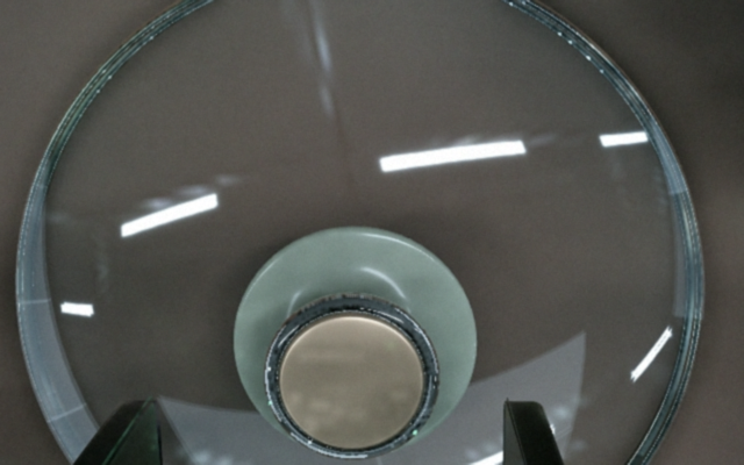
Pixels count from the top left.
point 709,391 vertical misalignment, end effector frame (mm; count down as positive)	+31
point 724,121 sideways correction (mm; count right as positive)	+115
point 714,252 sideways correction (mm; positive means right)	+115
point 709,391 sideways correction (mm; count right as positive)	+119
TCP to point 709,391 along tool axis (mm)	97
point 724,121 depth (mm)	244
